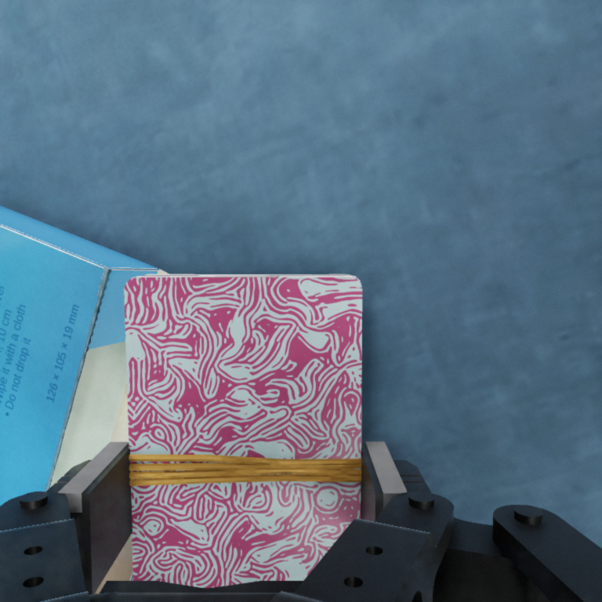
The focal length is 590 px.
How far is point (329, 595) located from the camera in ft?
0.24

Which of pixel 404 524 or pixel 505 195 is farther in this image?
pixel 505 195

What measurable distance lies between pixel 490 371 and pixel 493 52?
0.09 m

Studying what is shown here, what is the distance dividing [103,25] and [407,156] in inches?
4.20

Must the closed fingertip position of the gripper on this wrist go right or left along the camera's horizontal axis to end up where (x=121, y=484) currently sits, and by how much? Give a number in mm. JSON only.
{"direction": "left", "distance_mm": 29}

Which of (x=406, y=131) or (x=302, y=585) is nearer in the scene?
(x=302, y=585)

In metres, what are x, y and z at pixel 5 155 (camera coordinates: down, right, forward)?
(-0.049, -0.100, 0.200)

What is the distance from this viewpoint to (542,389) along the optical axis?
0.538 feet

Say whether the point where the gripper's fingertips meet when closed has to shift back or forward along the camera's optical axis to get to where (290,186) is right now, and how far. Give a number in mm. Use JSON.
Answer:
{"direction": "forward", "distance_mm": 22}

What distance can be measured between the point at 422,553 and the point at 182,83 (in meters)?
0.15

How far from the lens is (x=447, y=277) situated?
16.8 cm

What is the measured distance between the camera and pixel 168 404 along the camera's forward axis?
0.15m

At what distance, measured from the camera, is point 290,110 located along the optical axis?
176 millimetres

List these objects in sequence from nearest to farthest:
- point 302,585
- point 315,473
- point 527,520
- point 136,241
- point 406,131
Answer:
point 302,585
point 527,520
point 315,473
point 406,131
point 136,241

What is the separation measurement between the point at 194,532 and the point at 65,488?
1.60 inches

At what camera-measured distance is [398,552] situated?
3.31 inches

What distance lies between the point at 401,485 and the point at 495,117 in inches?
4.04

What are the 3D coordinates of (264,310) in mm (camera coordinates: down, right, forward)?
(2, -9, 144)

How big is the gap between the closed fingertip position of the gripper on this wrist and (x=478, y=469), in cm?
6.7

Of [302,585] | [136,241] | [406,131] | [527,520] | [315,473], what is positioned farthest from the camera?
[136,241]

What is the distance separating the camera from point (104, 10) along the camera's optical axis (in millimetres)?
188

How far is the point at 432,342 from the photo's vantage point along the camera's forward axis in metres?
0.17

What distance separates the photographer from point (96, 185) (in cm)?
19.3

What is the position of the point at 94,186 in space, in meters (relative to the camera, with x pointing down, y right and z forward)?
(-0.038, -0.068, 0.193)

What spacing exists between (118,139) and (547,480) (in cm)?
16.6

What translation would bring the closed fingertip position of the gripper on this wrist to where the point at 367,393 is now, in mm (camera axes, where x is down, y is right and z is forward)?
(-20, 34, 21)

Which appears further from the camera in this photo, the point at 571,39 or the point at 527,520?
the point at 571,39
